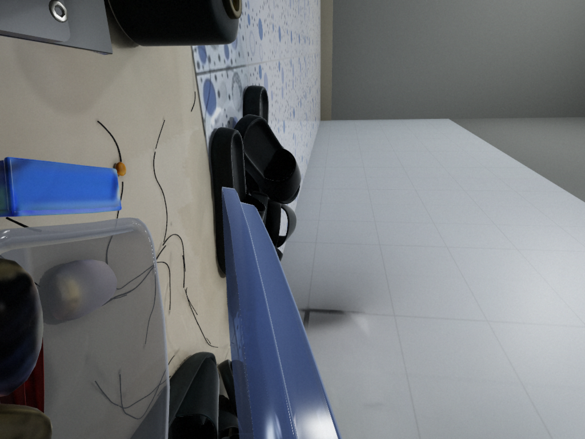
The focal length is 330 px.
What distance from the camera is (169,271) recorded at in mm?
401

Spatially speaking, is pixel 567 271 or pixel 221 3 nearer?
pixel 221 3

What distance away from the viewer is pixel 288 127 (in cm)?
135.6

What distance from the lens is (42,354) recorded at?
0.212m

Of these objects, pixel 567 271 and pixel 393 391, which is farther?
pixel 567 271

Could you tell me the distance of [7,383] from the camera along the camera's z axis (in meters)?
0.164

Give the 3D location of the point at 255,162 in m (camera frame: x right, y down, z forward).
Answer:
(-0.072, -0.111, 0.646)

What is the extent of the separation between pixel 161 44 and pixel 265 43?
65.6cm

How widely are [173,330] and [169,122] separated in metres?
0.255

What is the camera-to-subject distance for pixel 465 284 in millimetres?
1081

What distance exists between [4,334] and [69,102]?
16.9 centimetres

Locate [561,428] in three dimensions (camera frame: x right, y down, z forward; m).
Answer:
(0.537, 0.416, 0.666)

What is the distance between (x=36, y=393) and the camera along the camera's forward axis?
0.685 ft

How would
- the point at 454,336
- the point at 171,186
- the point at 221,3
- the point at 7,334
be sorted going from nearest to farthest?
the point at 7,334 < the point at 221,3 < the point at 171,186 < the point at 454,336

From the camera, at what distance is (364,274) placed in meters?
1.150

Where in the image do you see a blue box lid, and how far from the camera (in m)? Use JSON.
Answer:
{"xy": [286, 398], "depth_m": 0.072}

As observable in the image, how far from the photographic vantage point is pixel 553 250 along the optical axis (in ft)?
4.065

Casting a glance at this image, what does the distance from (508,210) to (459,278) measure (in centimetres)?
67.8

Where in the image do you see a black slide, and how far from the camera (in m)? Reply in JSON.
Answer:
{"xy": [260, 140], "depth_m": 0.640}
